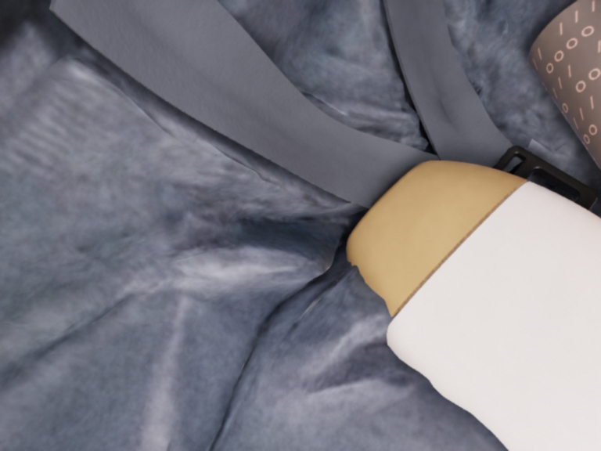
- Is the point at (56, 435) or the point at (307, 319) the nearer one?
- The nearer one is the point at (56, 435).
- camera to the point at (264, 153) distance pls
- That's 12.7 cm.
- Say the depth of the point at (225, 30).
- Somewhere near 11.4 cm.
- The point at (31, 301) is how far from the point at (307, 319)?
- I get 6.2 cm.
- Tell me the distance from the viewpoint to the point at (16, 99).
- About 9.8 cm.
